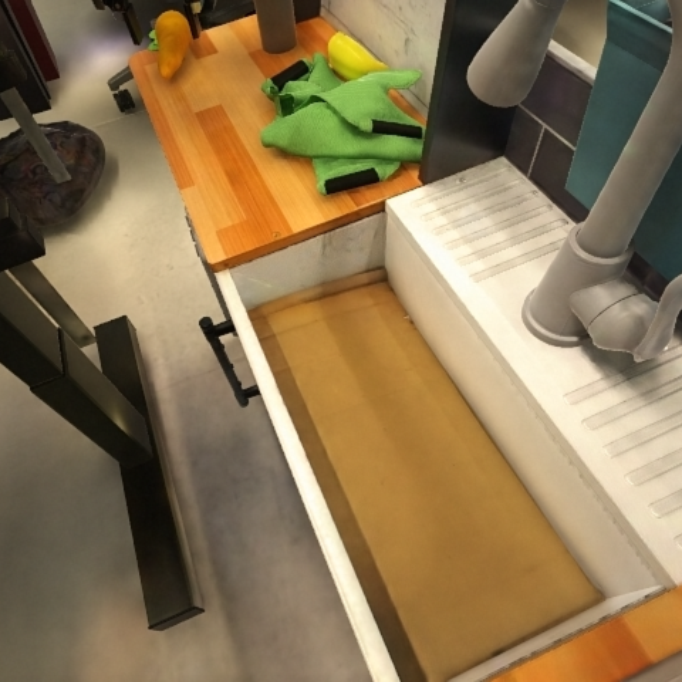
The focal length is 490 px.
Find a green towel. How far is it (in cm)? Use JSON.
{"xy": [350, 142], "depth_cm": 44.0}
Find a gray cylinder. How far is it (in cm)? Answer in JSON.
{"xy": [270, 24], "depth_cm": 55.1}
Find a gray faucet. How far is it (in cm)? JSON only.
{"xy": [658, 132], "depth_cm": 21.3}
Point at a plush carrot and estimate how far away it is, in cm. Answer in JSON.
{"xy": [174, 47], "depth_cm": 57.0}
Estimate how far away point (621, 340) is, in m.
0.273
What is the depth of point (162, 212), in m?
1.325
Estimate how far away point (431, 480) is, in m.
0.376
